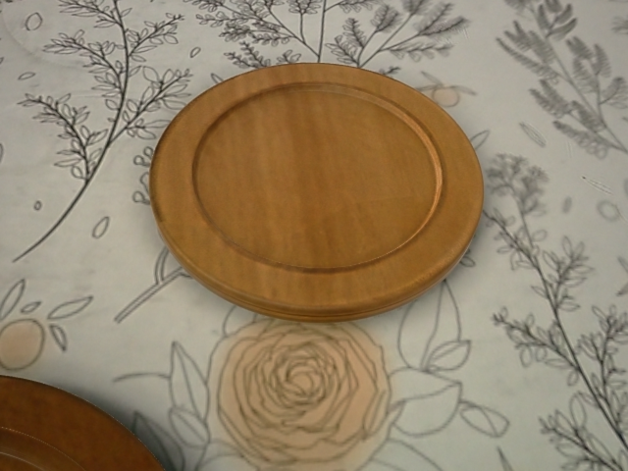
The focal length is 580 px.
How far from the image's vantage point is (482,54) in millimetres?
204

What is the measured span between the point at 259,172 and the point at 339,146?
2.4 centimetres

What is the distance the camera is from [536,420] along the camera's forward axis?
127 millimetres

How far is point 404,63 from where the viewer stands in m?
0.20

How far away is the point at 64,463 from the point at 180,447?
23mm

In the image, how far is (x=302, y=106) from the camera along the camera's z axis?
6.94 inches

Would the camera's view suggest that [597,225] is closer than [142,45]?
Yes

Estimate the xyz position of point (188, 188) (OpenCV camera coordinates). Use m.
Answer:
(-0.033, -0.012, 0.153)

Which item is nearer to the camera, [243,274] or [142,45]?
[243,274]

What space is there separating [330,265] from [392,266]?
0.01 m

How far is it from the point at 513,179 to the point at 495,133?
19 millimetres

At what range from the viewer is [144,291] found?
0.14 meters

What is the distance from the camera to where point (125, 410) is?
0.12 meters

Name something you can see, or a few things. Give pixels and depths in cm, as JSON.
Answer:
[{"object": "light brown coaster", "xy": [340, 153], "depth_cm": 16.5}]

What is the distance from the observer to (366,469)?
11.9 cm

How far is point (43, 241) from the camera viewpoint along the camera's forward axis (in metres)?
0.15

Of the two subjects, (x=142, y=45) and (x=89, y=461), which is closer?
(x=89, y=461)

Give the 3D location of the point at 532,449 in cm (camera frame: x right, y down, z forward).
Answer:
(4.6, 4.5, 12.3)
